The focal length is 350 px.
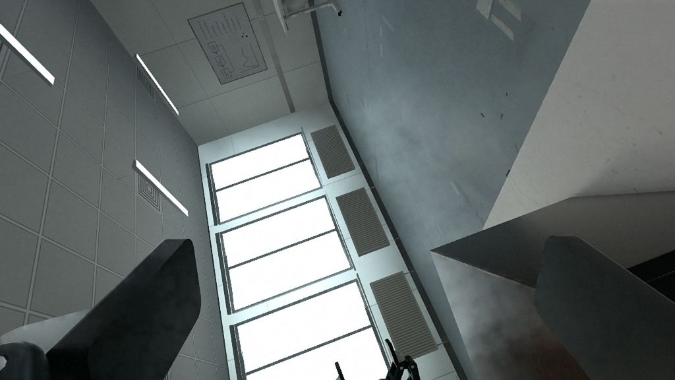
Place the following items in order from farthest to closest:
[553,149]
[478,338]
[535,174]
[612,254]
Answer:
[535,174] → [553,149] → [478,338] → [612,254]

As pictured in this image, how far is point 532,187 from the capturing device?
0.554 metres

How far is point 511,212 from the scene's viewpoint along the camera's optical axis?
0.643 metres

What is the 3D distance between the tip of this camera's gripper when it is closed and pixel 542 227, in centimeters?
34.4

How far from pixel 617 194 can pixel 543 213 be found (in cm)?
7.6

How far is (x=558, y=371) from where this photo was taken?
0.794 feet

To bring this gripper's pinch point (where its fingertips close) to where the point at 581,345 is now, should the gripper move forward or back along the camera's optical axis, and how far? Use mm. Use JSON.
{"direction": "back", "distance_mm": 28}

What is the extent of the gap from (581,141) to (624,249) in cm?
23.1

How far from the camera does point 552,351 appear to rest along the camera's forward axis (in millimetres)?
241

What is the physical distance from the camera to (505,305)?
0.289 meters

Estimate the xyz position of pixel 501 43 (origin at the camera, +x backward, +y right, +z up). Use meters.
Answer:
(-1.682, 0.782, 0.697)

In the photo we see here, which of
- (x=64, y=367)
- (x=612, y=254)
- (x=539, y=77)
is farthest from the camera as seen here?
(x=539, y=77)

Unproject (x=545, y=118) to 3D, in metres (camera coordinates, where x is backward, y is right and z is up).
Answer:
(-0.472, 0.278, 0.095)

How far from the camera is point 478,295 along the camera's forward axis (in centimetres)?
34.3

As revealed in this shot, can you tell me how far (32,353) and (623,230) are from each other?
0.353m

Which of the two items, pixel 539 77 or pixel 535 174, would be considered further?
pixel 539 77

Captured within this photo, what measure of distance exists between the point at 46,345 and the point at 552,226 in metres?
0.409

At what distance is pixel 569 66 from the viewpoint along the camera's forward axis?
0.404 m

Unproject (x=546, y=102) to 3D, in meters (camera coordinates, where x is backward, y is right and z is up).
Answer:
(-0.460, 0.272, 0.113)

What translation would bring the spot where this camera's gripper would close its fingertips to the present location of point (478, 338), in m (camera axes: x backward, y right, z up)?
(-0.292, 0.148, -0.149)

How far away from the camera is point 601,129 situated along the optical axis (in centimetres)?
39.3

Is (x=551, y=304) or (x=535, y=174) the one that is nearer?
(x=551, y=304)

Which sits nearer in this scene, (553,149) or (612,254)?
(612,254)

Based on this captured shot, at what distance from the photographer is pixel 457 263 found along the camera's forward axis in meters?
0.373

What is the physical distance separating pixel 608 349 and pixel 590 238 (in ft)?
0.892

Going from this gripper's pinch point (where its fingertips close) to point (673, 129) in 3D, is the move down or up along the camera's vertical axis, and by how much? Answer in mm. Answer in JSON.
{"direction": "up", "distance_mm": 70}

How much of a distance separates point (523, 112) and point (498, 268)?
165.9 centimetres
